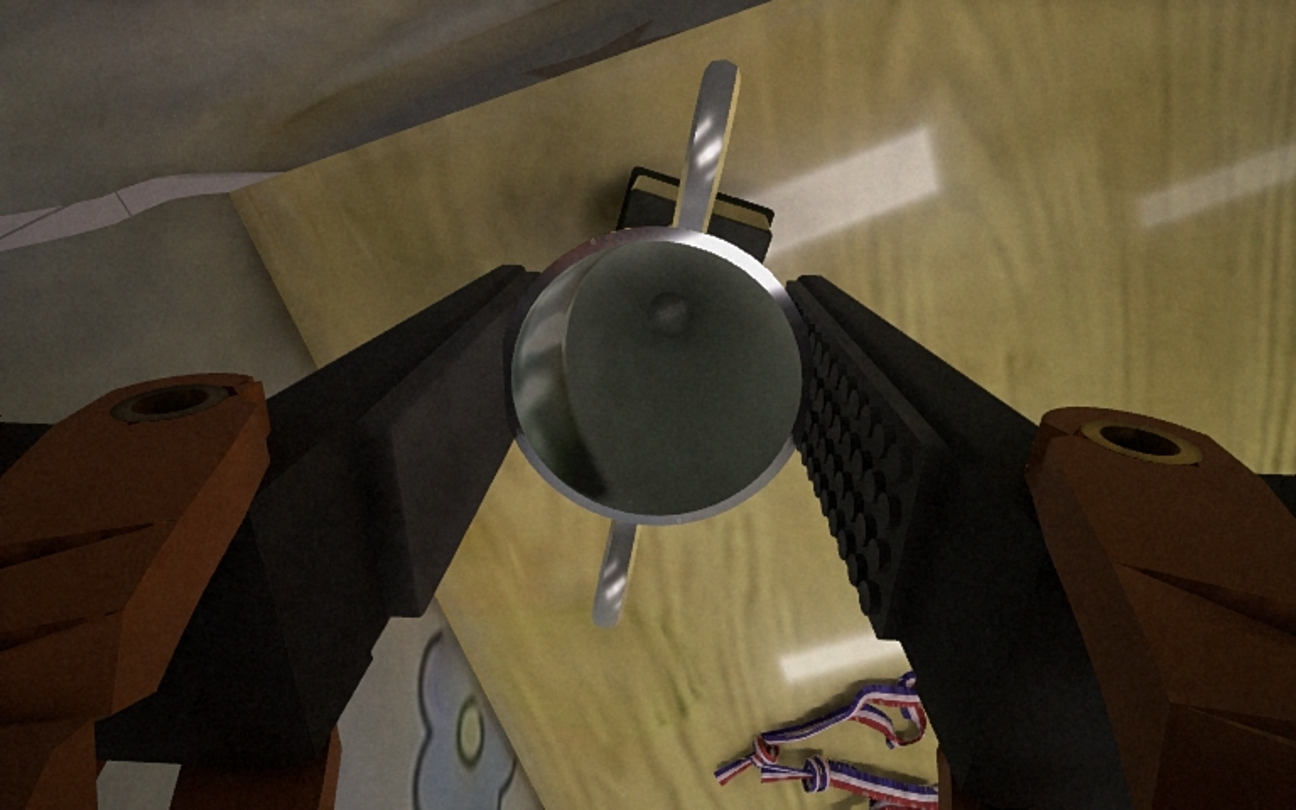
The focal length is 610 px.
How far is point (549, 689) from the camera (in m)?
0.29
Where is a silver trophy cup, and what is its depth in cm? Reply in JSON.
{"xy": [684, 383], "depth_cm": 12.3}
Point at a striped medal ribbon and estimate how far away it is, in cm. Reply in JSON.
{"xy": [868, 712], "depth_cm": 28.4}
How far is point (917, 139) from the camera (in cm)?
19.8
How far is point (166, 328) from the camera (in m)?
0.18
